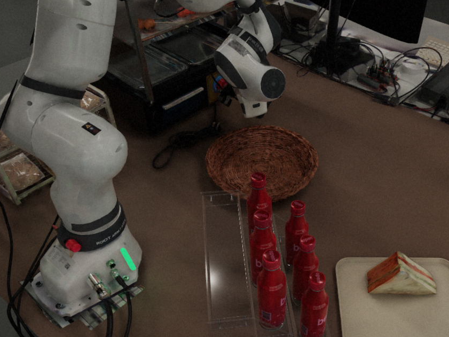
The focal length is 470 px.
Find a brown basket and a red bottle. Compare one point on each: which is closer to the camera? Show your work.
Brown basket: pixel (283, 175), depth: about 124.0 cm
Red bottle: pixel (267, 300), depth: about 77.2 cm
Comparison: 77.2 < 124.0
Closer: red bottle
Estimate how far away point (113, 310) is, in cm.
96.1
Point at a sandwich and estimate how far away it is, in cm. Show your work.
Position in the image: (386, 278)
Edge pixels: (364, 272), (429, 272)
Apparent span = 429 - 364 = 65 px
Real span: about 13.8 cm
Distance from the camera = focal length * real span / apparent span = 470 * 13.8 / 65 = 99.8 cm
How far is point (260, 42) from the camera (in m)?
1.090
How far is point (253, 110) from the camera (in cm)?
124.6
